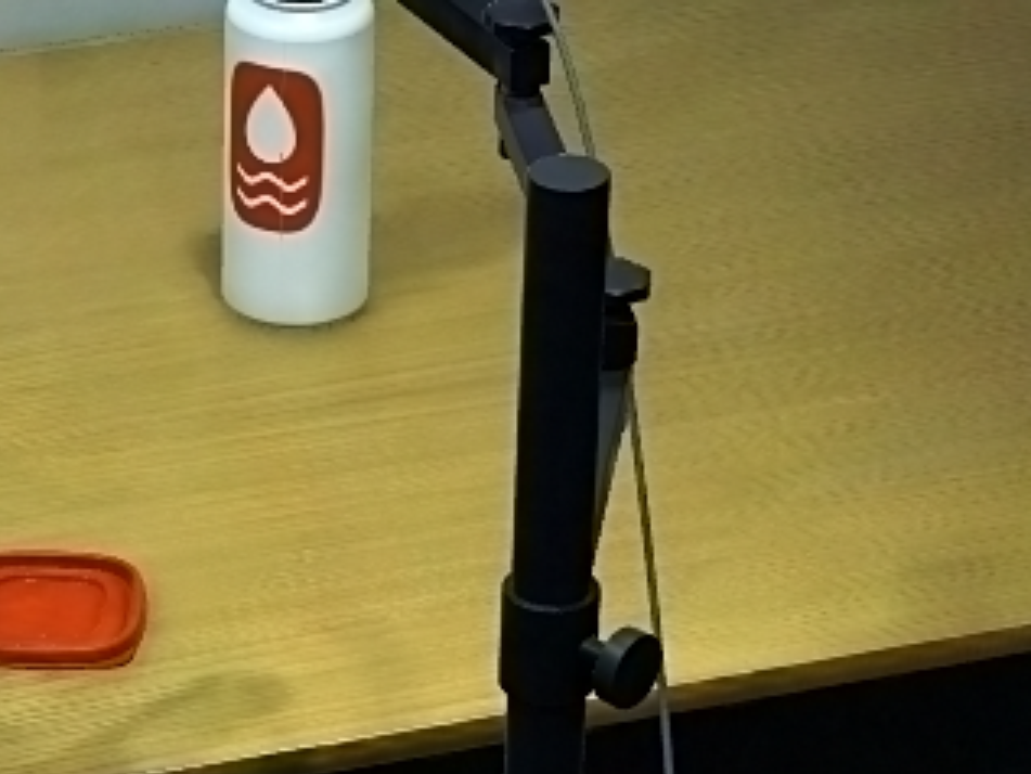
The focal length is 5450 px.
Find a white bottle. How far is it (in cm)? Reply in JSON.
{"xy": [287, 245], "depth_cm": 334.6}
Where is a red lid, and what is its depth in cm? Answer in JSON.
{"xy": [37, 629], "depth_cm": 306.0}
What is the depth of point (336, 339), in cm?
336.8
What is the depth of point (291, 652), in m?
3.054
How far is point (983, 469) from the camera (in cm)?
323.6
